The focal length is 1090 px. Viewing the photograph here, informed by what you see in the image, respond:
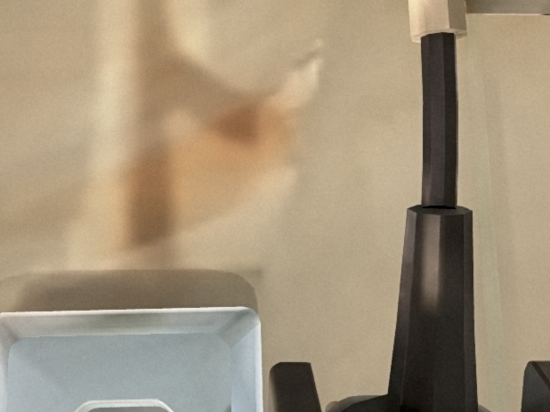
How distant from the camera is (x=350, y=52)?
0.358 metres

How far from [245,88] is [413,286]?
0.209 metres

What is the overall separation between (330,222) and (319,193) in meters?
0.010

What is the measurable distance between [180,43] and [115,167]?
47mm

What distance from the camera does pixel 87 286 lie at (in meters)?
0.333

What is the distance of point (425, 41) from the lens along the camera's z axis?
0.155m

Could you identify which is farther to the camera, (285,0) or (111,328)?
(285,0)

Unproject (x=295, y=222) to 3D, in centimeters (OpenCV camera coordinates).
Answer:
(0.6, 0.5, 34.0)

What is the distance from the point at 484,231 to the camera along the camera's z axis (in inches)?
13.37

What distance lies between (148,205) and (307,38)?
76 mm

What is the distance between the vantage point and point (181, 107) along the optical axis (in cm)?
35.1

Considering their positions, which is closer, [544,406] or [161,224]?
[544,406]

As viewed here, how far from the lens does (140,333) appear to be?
1.036ft

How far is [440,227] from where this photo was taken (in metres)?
0.149

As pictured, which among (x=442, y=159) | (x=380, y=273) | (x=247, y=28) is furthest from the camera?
(x=247, y=28)

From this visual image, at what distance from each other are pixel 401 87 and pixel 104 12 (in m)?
0.100

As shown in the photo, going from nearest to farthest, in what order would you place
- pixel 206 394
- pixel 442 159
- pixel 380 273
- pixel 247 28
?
pixel 442 159 → pixel 206 394 → pixel 380 273 → pixel 247 28

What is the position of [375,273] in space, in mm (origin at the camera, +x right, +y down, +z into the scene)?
(31, 21, 336)

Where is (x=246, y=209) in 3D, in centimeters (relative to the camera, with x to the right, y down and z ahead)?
(-0.9, 0.1, 34.1)

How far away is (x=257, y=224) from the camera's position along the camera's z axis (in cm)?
34.0

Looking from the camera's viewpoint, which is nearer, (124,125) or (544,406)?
(544,406)

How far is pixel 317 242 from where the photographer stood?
33.8cm
